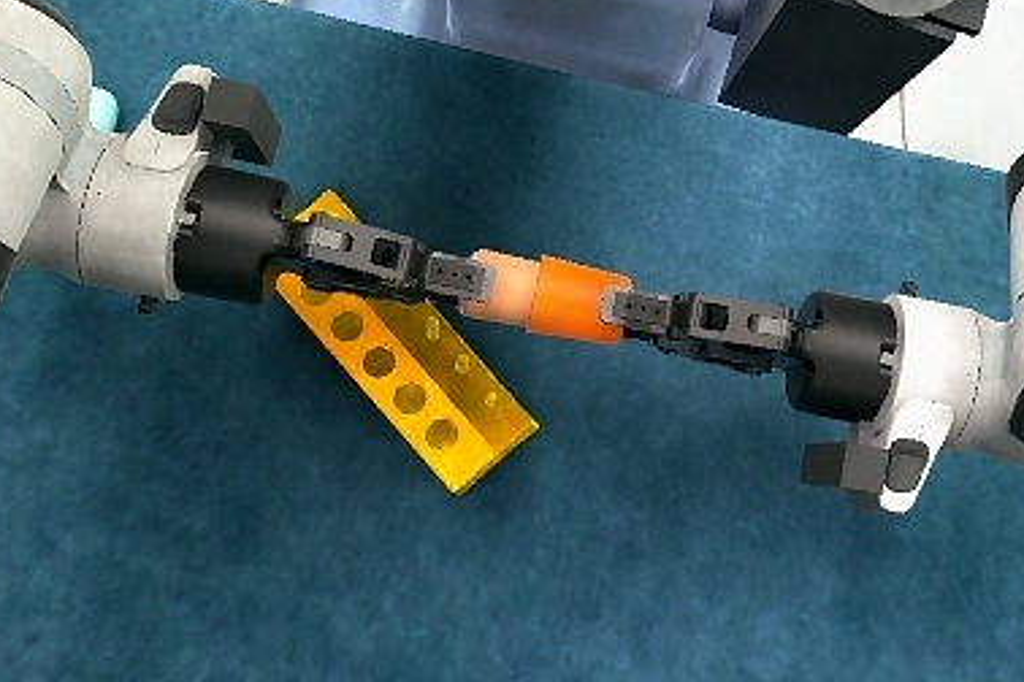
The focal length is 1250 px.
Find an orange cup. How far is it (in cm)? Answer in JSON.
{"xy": [556, 288], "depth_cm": 71.1}
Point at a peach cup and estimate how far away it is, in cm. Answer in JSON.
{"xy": [521, 285], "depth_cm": 71.3}
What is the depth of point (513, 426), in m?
0.904
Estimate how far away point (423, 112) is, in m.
0.947
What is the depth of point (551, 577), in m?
0.904
